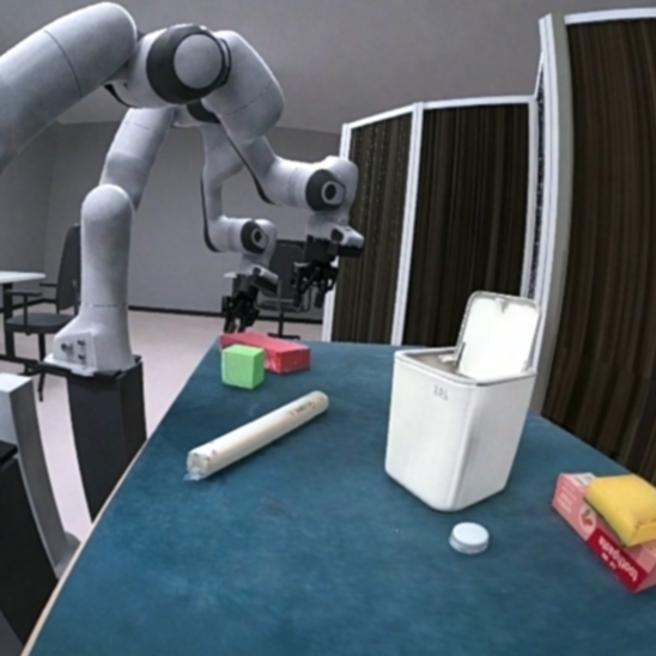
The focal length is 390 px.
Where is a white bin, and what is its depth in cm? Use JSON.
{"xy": [467, 413], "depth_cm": 36.6}
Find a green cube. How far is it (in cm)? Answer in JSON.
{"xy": [241, 363], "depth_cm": 74.8}
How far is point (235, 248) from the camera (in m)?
1.011
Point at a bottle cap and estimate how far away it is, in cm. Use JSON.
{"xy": [460, 534], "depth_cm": 33.5}
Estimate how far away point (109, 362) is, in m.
0.696
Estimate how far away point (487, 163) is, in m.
1.464
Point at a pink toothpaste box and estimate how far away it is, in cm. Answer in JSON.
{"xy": [643, 566], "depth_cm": 23.0}
